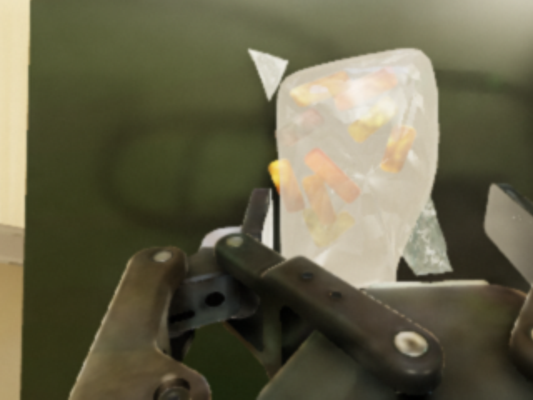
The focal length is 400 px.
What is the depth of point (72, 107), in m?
0.21
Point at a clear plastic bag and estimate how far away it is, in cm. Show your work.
Position in the image: (362, 169)
Opposite edges: (271, 177), (436, 163)
Apparent size = sqrt((436 - 271)**2 + (177 - 163)**2) = 166 px
Physical size ~ 8.7 cm
Depth = focal length * physical size / apparent size = 400 * 8.7 / 166 = 21.0 cm
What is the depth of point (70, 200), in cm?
22.6
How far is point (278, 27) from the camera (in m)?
0.20
